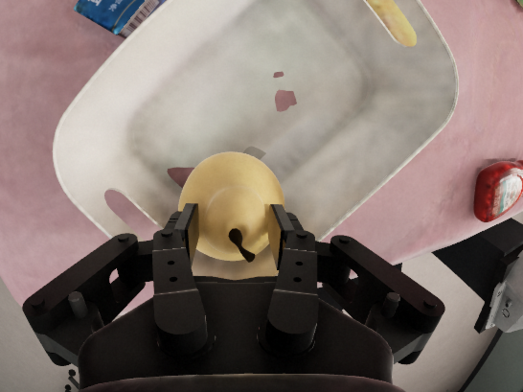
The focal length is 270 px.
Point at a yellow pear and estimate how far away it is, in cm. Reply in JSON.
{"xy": [233, 211], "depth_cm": 12.6}
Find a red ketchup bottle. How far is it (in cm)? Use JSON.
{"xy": [506, 191], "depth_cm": 23.8}
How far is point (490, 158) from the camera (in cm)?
26.3
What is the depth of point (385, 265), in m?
0.089
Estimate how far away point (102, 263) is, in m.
0.086
